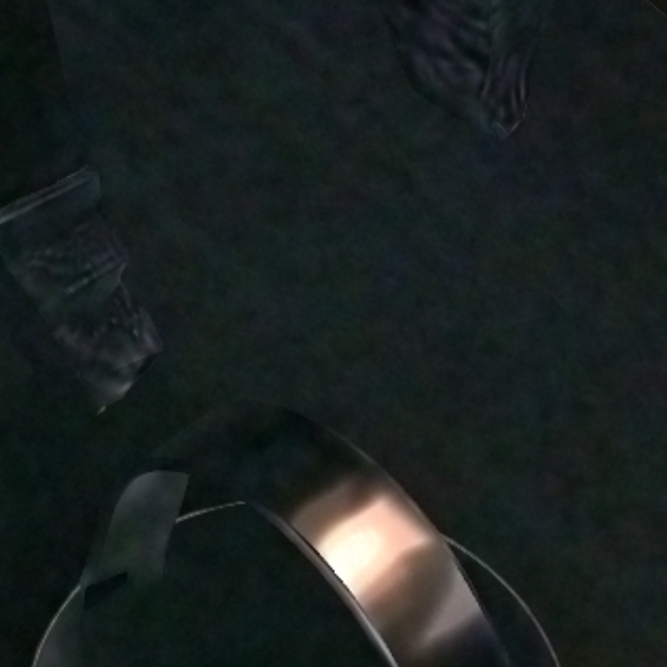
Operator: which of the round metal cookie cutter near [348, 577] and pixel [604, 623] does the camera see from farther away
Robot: pixel [604, 623]
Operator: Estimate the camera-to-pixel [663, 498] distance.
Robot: ~0.52m
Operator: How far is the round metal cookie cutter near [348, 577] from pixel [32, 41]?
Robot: ~0.07m
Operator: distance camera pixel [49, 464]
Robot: ~0.52m
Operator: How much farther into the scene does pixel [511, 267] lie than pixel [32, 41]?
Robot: ~0.17m
